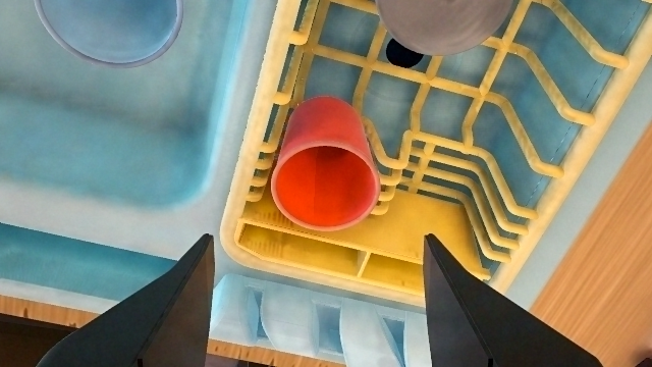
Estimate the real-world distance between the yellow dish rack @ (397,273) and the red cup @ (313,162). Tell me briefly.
0.06 meters
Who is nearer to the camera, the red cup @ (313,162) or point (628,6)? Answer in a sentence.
That would be point (628,6).
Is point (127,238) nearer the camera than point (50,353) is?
Nope
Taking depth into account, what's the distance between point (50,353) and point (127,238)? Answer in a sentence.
It comes to 0.17 meters.
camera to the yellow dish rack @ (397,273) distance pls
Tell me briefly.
Approximately 0.32 meters.
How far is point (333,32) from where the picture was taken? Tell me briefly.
Roughly 0.31 meters.
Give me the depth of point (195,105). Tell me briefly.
Looks like 0.33 meters.
